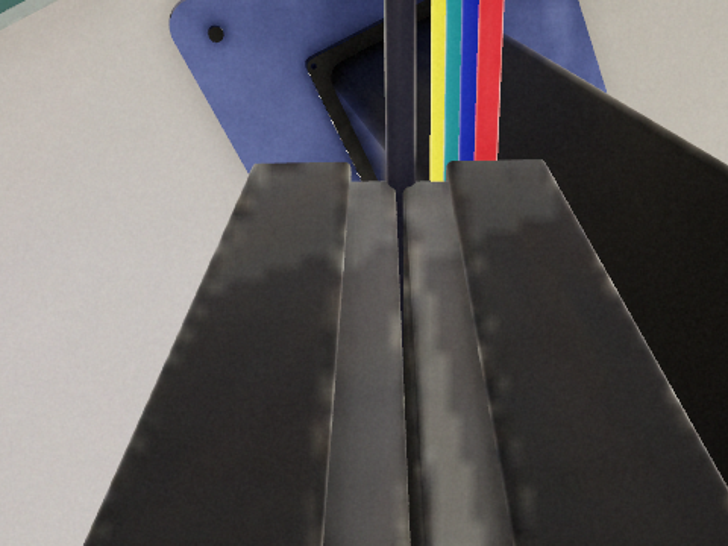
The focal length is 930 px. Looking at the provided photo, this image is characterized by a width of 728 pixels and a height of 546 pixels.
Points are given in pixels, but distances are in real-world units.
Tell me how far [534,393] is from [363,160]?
1025mm

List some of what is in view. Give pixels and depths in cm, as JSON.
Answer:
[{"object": "red wire", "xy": [486, 67], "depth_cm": 7.4}]

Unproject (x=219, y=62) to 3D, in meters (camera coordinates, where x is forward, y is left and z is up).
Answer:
(0.980, 0.152, 0.221)

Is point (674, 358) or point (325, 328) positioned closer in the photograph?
point (325, 328)

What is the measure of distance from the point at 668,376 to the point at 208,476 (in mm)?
434

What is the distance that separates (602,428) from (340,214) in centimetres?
2.4

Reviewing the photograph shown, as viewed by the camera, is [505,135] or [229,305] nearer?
[229,305]

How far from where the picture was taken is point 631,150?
2.009ft

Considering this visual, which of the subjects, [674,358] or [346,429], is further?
[674,358]

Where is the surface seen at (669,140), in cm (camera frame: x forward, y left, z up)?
(60.4, -19.9, 8.7)

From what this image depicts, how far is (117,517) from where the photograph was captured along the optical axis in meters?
0.03

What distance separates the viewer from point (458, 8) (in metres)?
0.08

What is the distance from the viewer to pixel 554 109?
0.70 meters

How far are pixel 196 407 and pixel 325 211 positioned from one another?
20mm

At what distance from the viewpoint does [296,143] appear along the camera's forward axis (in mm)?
1040

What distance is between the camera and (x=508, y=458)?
0.04m

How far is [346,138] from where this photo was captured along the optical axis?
1.04 metres

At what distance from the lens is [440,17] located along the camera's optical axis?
0.275ft
